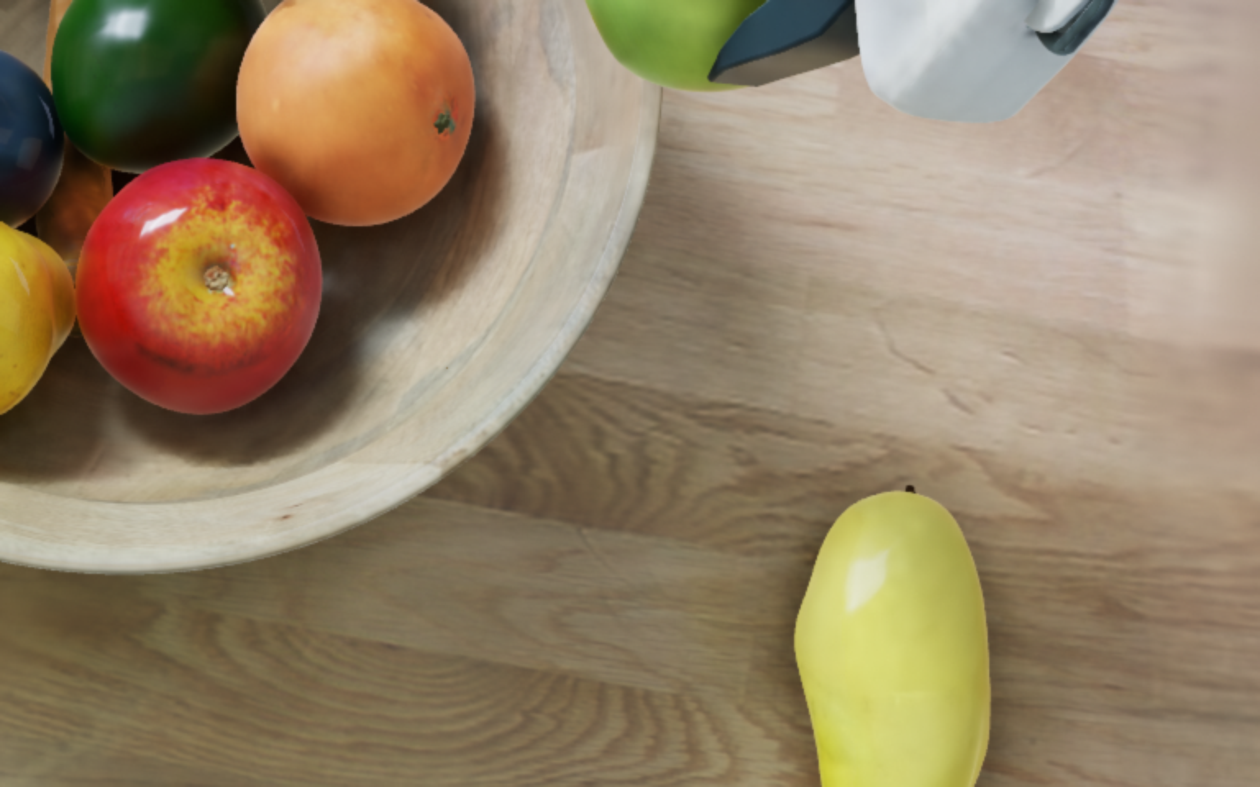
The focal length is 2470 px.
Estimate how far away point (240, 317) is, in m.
0.742
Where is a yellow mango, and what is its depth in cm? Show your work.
Pixel: (922, 599)
Opposite edges: (794, 643), (987, 633)
Size in pixels = sqrt((987 - 794)**2 + (643 - 633)**2) = 193 px
True size ~ 6.3 cm
Depth = focal length * true size / size in pixels = 2470 * 6.3 / 193 = 80.6 cm
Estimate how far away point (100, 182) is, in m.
0.808
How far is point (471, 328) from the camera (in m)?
0.775
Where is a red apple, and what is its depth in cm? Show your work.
Pixel: (219, 305)
Opposite edges: (124, 385), (276, 182)
Size in pixels = sqrt((276 - 124)**2 + (385 - 182)**2) = 254 px
True size ~ 7.8 cm
Depth = focal length * true size / size in pixels = 2470 * 7.8 / 254 = 75.9 cm
